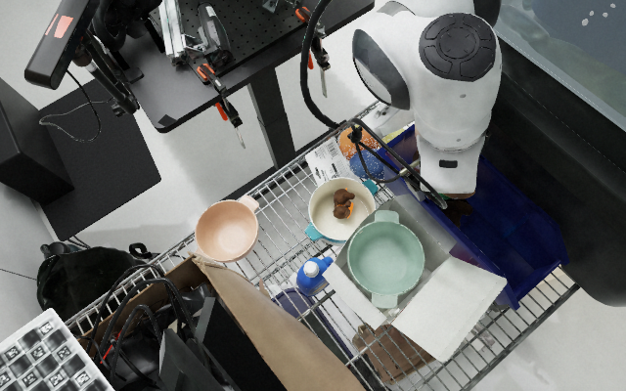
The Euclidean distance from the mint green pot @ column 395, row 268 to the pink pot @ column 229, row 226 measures 34.4 centimeters.
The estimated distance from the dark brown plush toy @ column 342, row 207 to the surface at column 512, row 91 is 35.5 centimeters.
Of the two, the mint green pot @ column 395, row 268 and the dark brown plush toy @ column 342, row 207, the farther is the dark brown plush toy.
